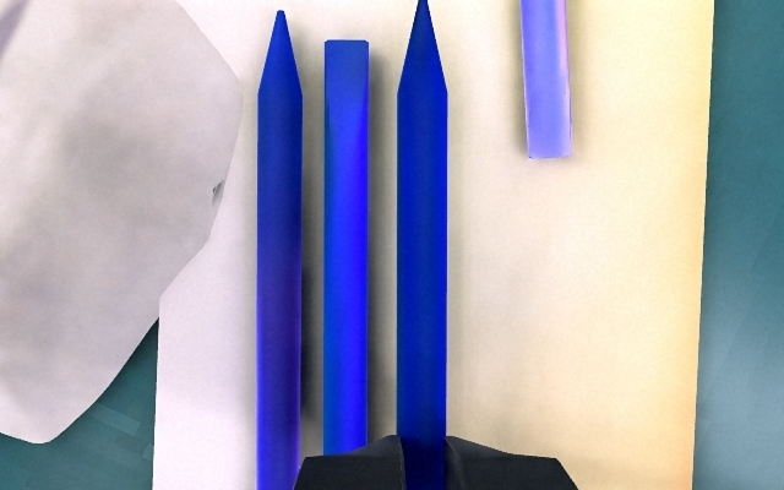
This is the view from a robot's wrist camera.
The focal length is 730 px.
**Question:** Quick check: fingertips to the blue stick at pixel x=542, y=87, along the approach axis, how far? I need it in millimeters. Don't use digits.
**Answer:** nine millimetres

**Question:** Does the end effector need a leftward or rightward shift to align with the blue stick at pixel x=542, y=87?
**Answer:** right

